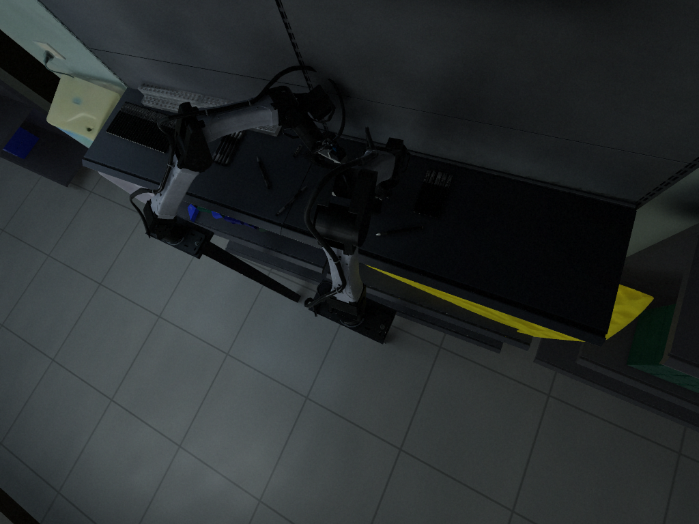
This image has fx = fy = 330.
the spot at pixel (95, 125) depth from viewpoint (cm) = 146.6
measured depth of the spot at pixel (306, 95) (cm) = 84.0
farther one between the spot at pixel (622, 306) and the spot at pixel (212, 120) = spot at pixel (622, 306)
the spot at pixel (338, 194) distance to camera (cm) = 57.2
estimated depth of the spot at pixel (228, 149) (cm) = 113.2
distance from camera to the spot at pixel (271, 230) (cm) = 103.8
